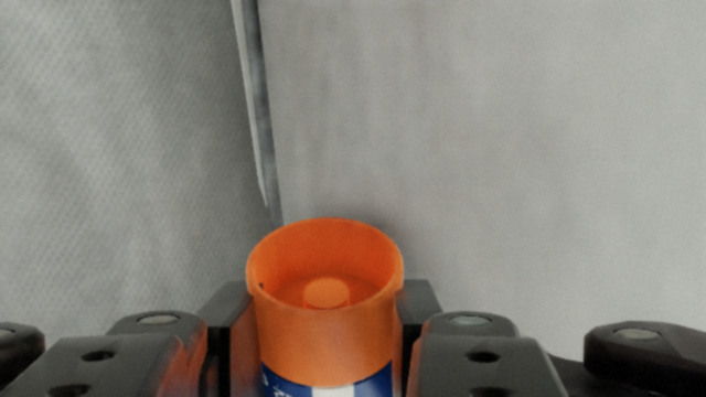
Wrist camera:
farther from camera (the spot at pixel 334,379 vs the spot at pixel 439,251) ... the spot at pixel 439,251
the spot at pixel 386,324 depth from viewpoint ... 12 centimetres
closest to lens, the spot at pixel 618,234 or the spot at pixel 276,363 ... the spot at pixel 276,363
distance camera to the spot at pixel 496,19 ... 14 centimetres
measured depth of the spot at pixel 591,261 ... 16 centimetres
